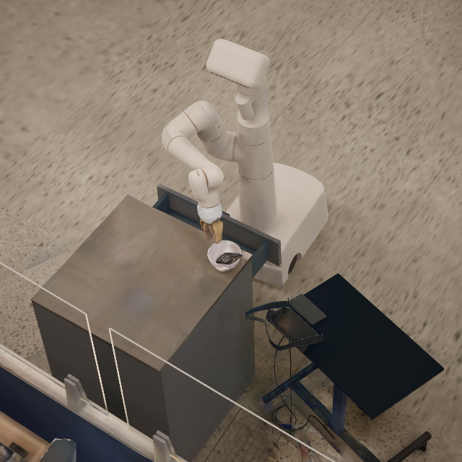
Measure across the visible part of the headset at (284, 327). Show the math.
Real span: about 23.8 cm
Opposite edges: (260, 305), (306, 348)
Apparent span = sqrt((306 - 260)^2 + (348 - 305)^2) = 63 px
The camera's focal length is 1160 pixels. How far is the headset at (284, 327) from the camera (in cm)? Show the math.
Distance = focal length * real span / apparent span = 1160 * 23.8 / 63 = 438.2 cm
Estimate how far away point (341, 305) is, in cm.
460.6
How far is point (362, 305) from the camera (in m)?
4.603
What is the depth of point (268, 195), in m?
5.146
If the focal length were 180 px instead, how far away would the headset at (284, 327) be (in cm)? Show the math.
Distance = focal length * real span / apparent span = 180 * 23.8 / 63 = 68.0 cm
